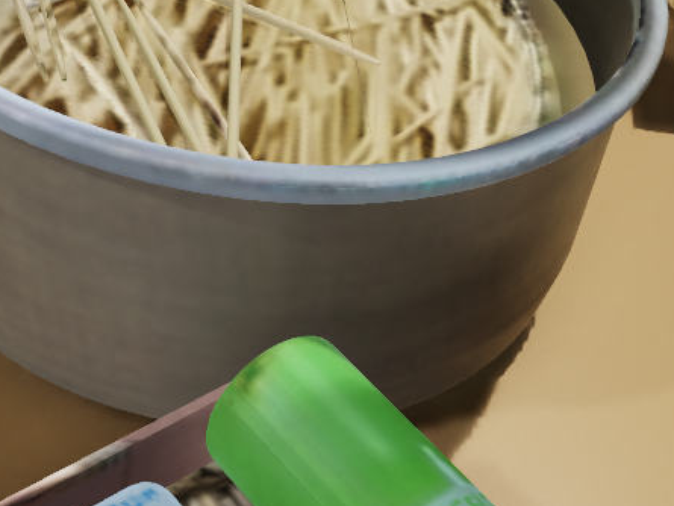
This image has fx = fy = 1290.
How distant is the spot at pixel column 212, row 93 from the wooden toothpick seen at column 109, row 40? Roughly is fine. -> 2 cm.
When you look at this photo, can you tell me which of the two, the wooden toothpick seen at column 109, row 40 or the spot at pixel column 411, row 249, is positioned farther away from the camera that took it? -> The wooden toothpick seen at column 109, row 40.
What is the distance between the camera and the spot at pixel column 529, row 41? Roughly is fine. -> 21 cm.
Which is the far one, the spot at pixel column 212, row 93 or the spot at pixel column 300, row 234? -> The spot at pixel column 212, row 93.
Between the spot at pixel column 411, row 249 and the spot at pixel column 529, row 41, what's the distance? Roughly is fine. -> 7 cm.
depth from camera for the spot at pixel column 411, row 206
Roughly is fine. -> 15 cm.
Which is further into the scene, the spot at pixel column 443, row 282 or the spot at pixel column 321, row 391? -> The spot at pixel column 443, row 282.
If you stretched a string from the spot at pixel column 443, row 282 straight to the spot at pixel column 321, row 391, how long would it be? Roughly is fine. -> 3 cm.
